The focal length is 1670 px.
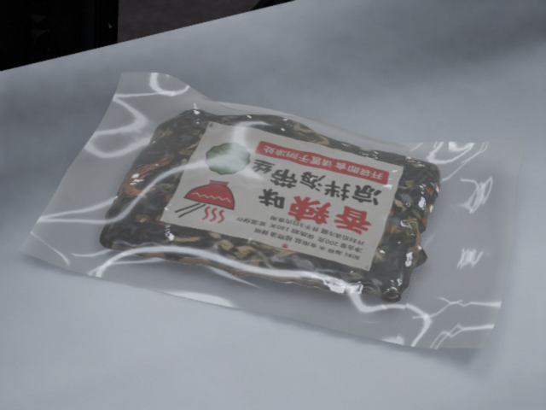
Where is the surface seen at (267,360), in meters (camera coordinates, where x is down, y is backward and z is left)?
(0.081, -0.874, 0.003)

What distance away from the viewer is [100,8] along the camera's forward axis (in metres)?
1.423

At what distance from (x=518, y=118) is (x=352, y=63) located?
0.387 ft

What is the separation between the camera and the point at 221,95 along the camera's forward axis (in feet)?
3.525

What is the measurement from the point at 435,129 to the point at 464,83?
6.3 cm

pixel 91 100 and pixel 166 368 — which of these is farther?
pixel 91 100

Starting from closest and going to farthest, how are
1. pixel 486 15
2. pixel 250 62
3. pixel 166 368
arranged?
1. pixel 166 368
2. pixel 250 62
3. pixel 486 15

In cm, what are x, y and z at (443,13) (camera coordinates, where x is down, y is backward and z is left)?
(-13.6, -118.5, -12.1)

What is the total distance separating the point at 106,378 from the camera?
852 mm

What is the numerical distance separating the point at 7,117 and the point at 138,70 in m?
0.101

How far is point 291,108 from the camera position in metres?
1.069

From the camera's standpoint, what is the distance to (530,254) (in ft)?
3.172

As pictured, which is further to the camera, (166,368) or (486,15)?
(486,15)

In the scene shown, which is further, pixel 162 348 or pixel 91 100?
pixel 91 100

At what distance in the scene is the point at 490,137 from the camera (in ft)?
3.482

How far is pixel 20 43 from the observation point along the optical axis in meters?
1.438

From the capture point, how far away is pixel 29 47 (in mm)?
1445

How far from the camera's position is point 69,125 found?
1032 mm

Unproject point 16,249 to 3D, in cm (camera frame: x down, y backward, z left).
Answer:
(2.5, -92.9, 14.2)

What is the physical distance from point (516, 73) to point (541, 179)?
12.2 centimetres

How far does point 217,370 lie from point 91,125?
0.760ft

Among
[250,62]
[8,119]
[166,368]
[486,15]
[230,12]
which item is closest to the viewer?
[166,368]

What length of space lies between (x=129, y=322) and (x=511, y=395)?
0.204 metres
